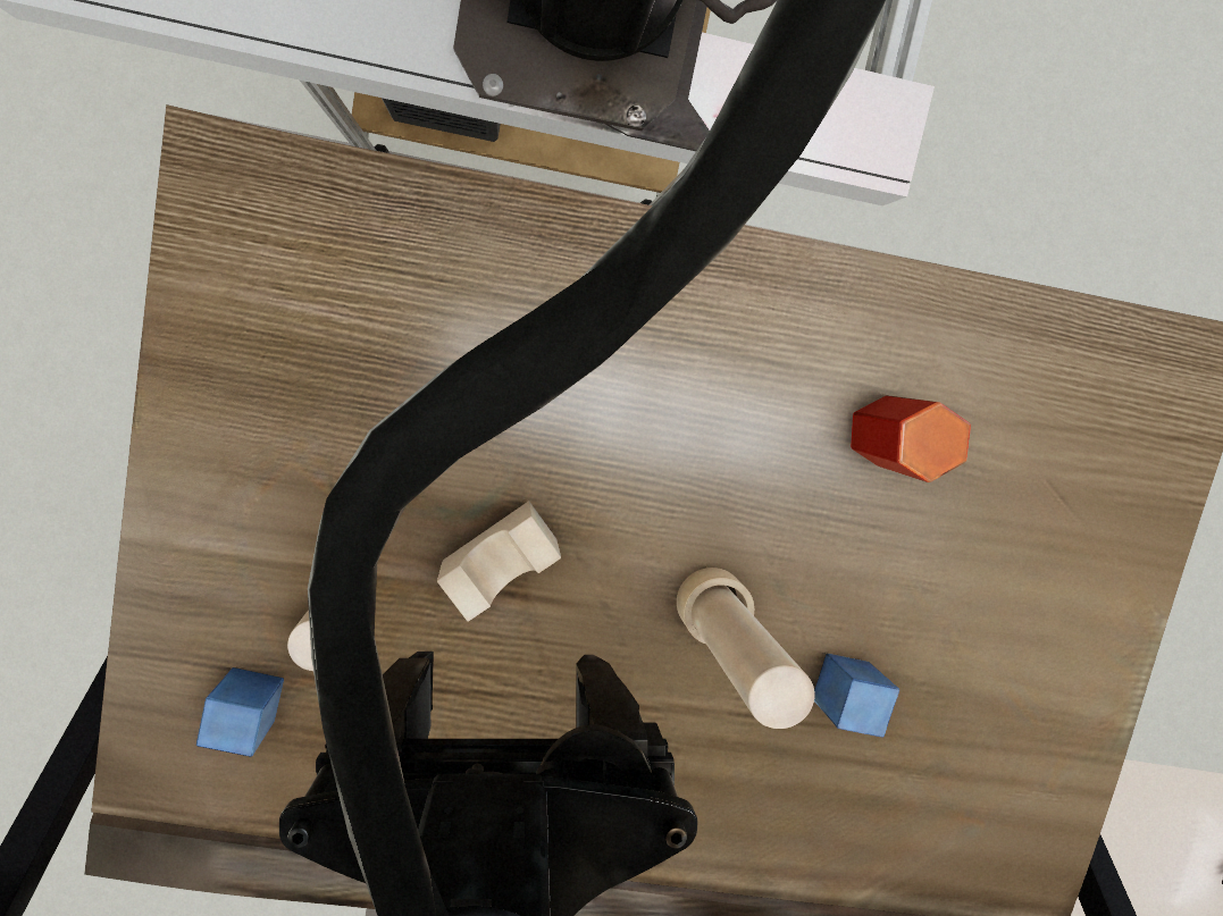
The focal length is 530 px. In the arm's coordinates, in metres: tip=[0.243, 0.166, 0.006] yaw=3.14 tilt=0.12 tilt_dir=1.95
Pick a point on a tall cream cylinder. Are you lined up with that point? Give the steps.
Tall cream cylinder: pixel (760, 681)
Spot straight below the gripper: (507, 569)
Offset right in the image ≈ 0.109 m
Offset up in the image ≈ -0.022 m
Image right, in the arm's axes = (cos(yaw), sin(yaw)) = (cos(3.14), sin(3.14)) = (-1.000, 0.002)
Image up, in the arm's axes = (-sin(yaw), cos(yaw)) = (-0.002, -1.000)
Move = offset right × image right + offset up × image up = 0.109 × (-1.000, 0.002) + (-0.022) × (-0.002, -1.000) = (-0.109, 0.022) m
Goal = tip + move = (0.243, 0.166) + (-0.109, 0.022) = (0.134, 0.188) m
Distance to move = √((-0.109)² + 0.022²) = 0.111 m
Lined up (within 0.02 m)? 0.111 ≥ 0.02, so no
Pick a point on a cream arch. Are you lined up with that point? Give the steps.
Cream arch: pixel (539, 551)
Spot straight below the gripper: (507, 569)
Offset right in the image ≈ 0.017 m
Offset up in the image ≈ 0.015 m
Image right, in the arm's axes = (cos(yaw), sin(yaw)) = (cos(3.14), sin(3.14)) = (-1.000, 0.002)
Image up, in the arm's axes = (-sin(yaw), cos(yaw)) = (-0.002, -1.000)
Move = offset right × image right + offset up × image up = 0.017 × (-1.000, 0.002) + 0.015 × (-0.002, -1.000) = (-0.017, -0.015) m
Goal = tip + move = (0.243, 0.166) + (-0.017, -0.015) = (0.226, 0.151) m
Distance to move = √((-0.017)² + (-0.015)²) = 0.023 m
Lined up (within 0.02 m)? 0.023 ≥ 0.02, so no
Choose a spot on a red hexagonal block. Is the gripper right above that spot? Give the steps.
Red hexagonal block: pixel (903, 439)
Spot straight below the gripper: (507, 569)
Offset right in the image ≈ 0.203 m
Offset up in the image ≈ 0.074 m
Image right, in the arm's axes = (cos(yaw), sin(yaw)) = (cos(3.14), sin(3.14)) = (-1.000, 0.002)
Image up, in the arm's axes = (-sin(yaw), cos(yaw)) = (-0.002, -1.000)
Move = offset right × image right + offset up × image up = 0.203 × (-1.000, 0.002) + 0.074 × (-0.002, -1.000) = (-0.203, -0.074) m
Goal = tip + move = (0.243, 0.166) + (-0.203, -0.074) = (0.040, 0.092) m
Distance to move = √((-0.203)² + (-0.074)²) = 0.216 m
Lined up (within 0.02 m)? 0.216 ≥ 0.02, so no
